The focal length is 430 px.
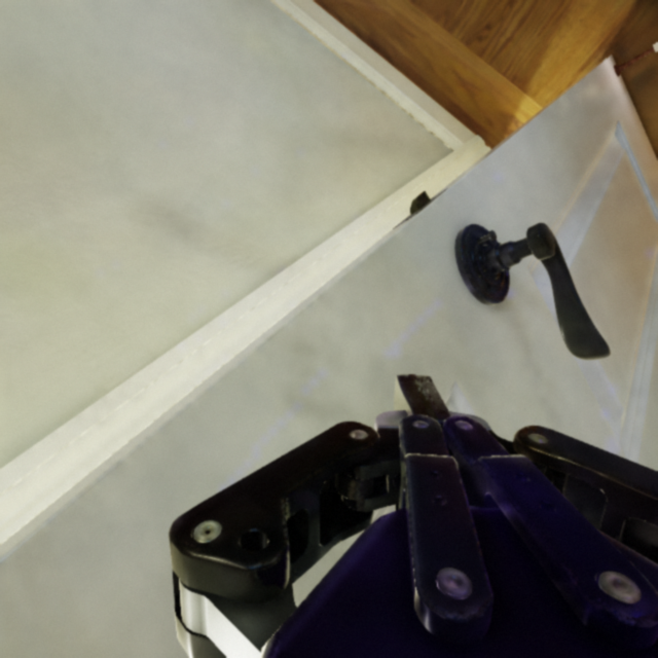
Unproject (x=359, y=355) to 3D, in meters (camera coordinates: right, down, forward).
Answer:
(0.016, 0.014, 0.231)

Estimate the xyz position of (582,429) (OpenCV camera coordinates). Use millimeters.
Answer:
(229, 90, 385)

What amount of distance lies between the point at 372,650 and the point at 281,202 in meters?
0.71

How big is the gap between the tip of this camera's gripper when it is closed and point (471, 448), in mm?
59

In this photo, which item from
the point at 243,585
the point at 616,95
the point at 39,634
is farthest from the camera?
the point at 616,95

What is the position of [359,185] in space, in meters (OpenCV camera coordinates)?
(0.059, -0.279, 0.828)

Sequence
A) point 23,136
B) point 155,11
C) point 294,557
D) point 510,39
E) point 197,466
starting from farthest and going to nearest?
1. point 510,39
2. point 155,11
3. point 23,136
4. point 197,466
5. point 294,557

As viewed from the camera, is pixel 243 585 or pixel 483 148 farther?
pixel 483 148

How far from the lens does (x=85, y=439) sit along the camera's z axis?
41.1 cm

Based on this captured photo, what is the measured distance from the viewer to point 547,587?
0.07 m

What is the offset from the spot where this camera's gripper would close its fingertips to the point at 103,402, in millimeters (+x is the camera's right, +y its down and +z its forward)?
(-261, 47, 265)

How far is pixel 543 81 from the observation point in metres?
0.99

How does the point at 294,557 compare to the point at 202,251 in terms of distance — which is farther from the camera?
the point at 202,251

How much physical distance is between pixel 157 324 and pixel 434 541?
499 mm

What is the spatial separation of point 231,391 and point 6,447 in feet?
1.13

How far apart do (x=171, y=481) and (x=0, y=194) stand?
556 millimetres

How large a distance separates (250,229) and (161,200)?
0.432 ft

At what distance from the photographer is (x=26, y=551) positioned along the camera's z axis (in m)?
0.13

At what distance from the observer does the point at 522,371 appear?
13.38 inches

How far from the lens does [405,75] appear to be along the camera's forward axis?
115.9 centimetres

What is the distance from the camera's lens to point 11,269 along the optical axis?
1.588ft

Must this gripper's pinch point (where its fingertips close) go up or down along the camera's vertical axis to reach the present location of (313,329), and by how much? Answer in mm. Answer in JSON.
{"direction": "up", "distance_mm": 27}

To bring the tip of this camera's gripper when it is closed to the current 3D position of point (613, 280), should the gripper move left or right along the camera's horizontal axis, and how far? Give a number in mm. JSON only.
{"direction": "right", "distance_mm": 329}

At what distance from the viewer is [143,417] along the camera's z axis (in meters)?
0.45

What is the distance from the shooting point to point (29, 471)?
1.244 feet

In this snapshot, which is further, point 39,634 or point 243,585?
point 39,634

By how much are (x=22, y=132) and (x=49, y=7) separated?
349 millimetres
